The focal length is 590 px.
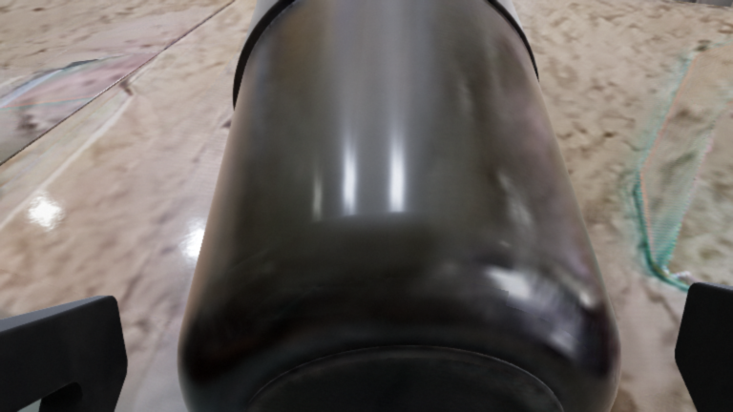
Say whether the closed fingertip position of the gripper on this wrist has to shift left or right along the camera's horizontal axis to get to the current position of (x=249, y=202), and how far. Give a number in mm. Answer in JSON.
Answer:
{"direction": "left", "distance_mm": 22}

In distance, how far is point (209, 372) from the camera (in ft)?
0.256

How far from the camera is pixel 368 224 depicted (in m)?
0.071

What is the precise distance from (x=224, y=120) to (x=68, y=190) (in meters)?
0.059

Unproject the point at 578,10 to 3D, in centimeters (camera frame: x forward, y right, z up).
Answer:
(30.0, 10.8, 10.0)

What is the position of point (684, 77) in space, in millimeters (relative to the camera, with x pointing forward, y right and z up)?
(244, 131, 53)

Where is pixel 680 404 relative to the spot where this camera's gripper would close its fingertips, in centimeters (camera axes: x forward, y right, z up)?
(3.4, 6.3, -2.4)

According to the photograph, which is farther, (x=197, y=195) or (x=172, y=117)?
(x=172, y=117)

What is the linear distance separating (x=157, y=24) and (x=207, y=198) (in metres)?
0.145

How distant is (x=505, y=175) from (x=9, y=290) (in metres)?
0.136

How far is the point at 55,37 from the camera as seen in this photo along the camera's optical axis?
0.276 meters

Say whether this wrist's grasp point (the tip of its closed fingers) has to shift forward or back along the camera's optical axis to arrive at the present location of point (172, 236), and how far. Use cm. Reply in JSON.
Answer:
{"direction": "forward", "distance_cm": 7.6}

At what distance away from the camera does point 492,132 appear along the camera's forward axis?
0.291 feet

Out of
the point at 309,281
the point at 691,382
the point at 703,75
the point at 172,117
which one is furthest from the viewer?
the point at 703,75

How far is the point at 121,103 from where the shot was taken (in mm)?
228

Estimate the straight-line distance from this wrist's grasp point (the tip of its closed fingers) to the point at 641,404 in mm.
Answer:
69

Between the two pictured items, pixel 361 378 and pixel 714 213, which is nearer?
pixel 361 378

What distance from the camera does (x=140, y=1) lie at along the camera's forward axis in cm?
31.1

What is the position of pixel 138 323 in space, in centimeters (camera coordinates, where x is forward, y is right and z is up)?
(14.6, -5.6, -2.9)

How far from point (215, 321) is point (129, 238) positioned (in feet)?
0.346

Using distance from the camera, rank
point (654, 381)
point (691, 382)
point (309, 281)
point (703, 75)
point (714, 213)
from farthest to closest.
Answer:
1. point (703, 75)
2. point (714, 213)
3. point (654, 381)
4. point (691, 382)
5. point (309, 281)

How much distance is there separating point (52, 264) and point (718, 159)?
0.689ft

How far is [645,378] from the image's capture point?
0.438ft

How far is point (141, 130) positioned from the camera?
214 millimetres

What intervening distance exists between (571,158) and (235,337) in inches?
6.11

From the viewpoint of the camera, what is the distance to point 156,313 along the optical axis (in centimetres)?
14.8

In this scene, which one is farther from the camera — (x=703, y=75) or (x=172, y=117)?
(x=703, y=75)
